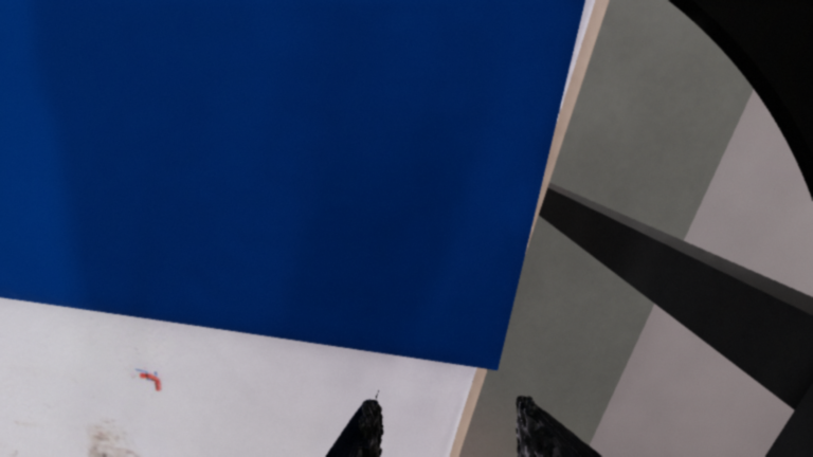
- how much up/down does the arm need to go, in the end effector's frame, to face the point at column 432, row 135 straight on
Round it. Reply in plain English.
- For the arm to point straight at the point at column 432, row 135, its up/down shift in the gripper's own frame is 0.07 m up.
- Where do I need to move, side to side and up and down, to be pointing at the point at column 25, row 103? Round it. Reply in plain English.
- For the TCP to aim directly at the point at column 25, row 103, the required in-plane correction is 0.15 m left and 0.08 m up.
- What is the projected distance from the fingertips to the point at column 432, row 135 along the approach direction? Round it. Reply in plain English.
- The fingertips would draw even with the point at column 432, row 135 after a forward move of 0.05 m.
- The point at column 13, row 309 — left of the gripper or not?
- yes
- From the fingertips, how far forward (along the gripper axis) is the point at column 13, row 309? Round it. Reply in plain English.
- The point at column 13, row 309 lies ahead of the gripper tips, along the gripper axis, by 0.06 m.
- By how much should the gripper move forward to bring its tips level with the point at column 25, row 103? Round it. Reply in plain English.
- Depth-wise, along the approach, the point at column 25, row 103 lies in front of the fingers by 0.06 m.
